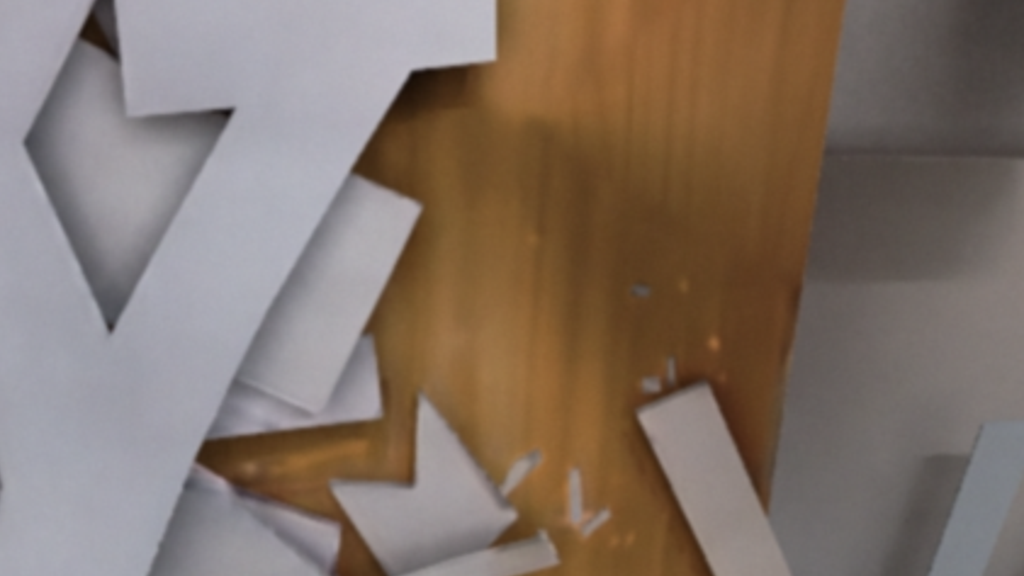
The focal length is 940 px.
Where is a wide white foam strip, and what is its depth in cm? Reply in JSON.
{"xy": [745, 555], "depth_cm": 26.9}
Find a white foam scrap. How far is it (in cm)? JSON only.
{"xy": [404, 533], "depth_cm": 26.8}
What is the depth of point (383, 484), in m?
0.264
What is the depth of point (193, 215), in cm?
22.3
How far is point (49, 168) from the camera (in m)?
0.227
